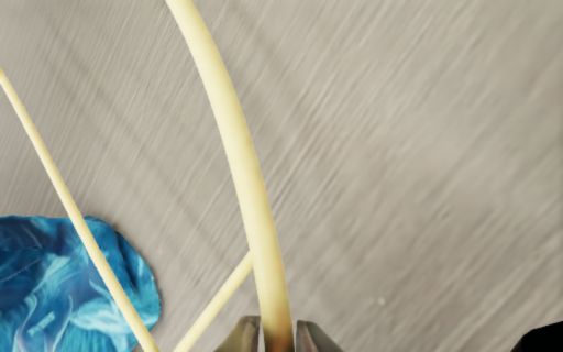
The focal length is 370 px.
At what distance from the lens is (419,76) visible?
156 millimetres

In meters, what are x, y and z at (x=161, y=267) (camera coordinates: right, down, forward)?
(-0.077, 0.059, 0.238)

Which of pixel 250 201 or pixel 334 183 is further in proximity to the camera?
pixel 334 183

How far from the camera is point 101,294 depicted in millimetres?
249

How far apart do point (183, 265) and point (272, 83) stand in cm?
12.2

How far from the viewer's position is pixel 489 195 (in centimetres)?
13.9

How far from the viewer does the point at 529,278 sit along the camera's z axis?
13.1 centimetres

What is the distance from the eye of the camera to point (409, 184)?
0.510 feet

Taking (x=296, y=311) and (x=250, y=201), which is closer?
(x=250, y=201)

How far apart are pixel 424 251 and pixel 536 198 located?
0.143 ft

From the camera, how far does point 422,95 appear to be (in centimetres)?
15.5

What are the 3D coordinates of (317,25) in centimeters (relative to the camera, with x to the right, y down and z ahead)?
(1.8, -7.5, 18.5)

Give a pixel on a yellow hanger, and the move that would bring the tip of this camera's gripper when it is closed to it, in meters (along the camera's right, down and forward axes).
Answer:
[197, 39], offset (-0.028, -0.088, 0.012)

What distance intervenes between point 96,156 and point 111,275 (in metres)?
0.17

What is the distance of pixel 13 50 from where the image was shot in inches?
15.17

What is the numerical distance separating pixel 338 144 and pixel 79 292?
21.6 cm

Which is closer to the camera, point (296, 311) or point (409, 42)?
point (409, 42)

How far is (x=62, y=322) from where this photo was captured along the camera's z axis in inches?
10.61
